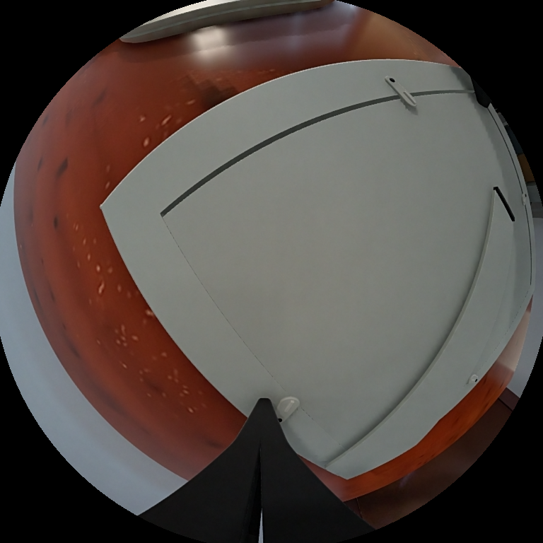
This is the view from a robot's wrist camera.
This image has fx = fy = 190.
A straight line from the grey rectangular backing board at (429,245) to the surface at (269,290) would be 68mm long.
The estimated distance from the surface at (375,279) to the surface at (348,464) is 133mm.
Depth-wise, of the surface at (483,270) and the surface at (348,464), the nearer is the surface at (483,270).
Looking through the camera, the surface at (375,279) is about 63mm away.
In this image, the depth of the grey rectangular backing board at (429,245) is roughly 60mm.
